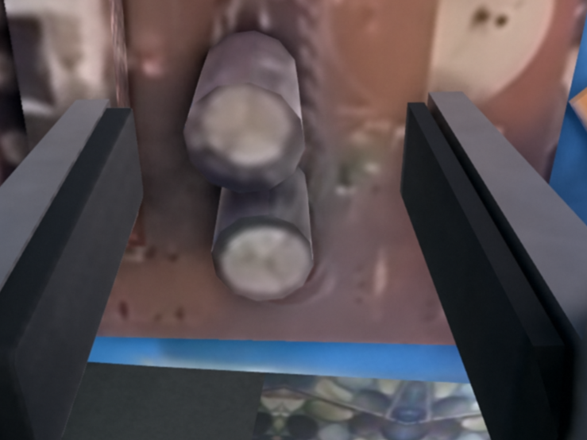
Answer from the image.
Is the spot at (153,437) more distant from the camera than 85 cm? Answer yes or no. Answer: no
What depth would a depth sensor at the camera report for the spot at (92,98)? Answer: approximately 9.4 cm
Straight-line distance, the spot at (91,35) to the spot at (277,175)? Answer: approximately 3.3 cm
